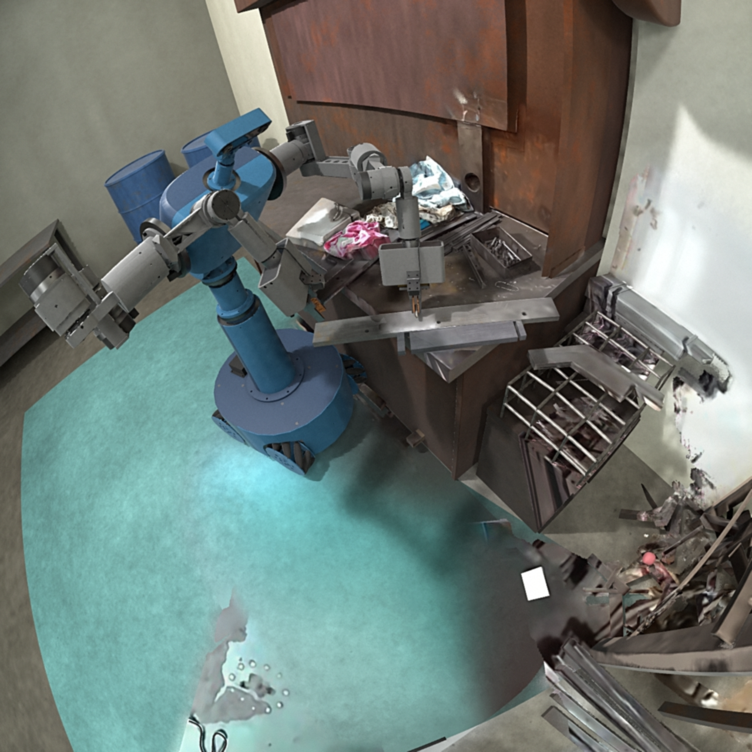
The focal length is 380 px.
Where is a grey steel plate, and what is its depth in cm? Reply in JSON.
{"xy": [456, 333], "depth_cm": 82.7}
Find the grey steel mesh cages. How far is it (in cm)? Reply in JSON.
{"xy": [627, 423], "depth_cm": 76.4}
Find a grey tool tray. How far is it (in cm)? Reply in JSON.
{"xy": [522, 264], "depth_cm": 92.0}
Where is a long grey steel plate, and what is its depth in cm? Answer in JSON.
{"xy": [425, 319], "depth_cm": 86.7}
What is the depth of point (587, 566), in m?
1.10
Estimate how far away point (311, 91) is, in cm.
142.0
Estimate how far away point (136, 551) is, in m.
1.35
